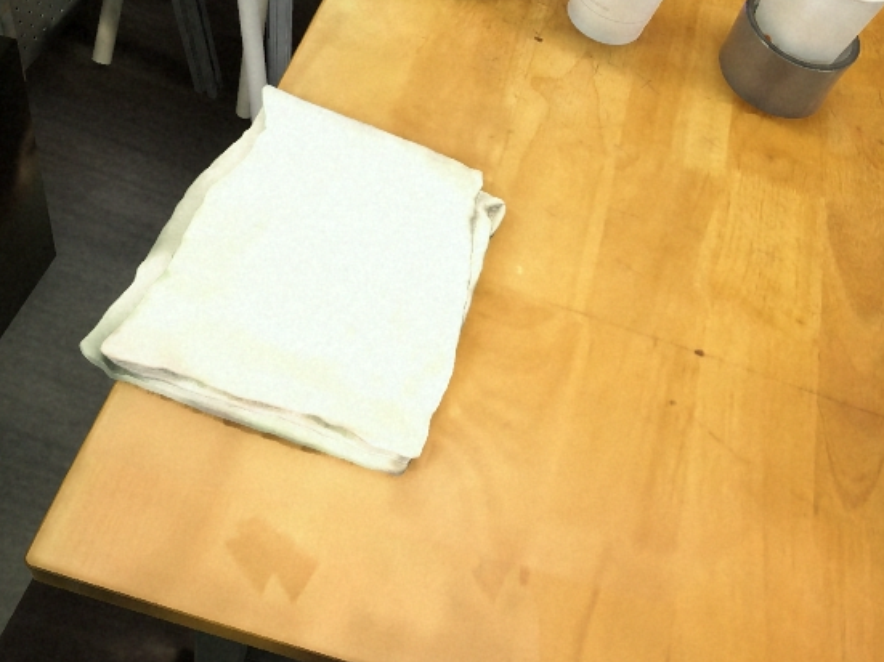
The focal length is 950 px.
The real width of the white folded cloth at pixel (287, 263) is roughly 0.17m.
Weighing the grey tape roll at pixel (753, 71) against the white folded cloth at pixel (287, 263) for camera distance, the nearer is the white folded cloth.
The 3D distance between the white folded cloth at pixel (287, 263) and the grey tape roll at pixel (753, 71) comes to 0.38m.
